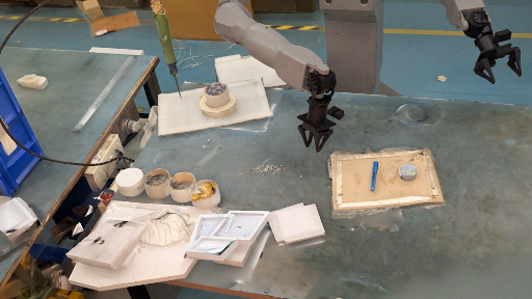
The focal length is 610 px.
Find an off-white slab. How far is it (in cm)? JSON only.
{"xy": [158, 260], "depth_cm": 174.0}
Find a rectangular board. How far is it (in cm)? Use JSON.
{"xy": [395, 189], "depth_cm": 184.6}
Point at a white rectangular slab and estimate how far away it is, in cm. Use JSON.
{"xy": [189, 119], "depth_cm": 217.6}
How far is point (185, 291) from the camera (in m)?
2.67
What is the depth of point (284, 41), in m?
1.84
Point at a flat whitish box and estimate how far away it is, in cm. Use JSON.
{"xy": [125, 234], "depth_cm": 174.8}
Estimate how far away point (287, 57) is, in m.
1.78
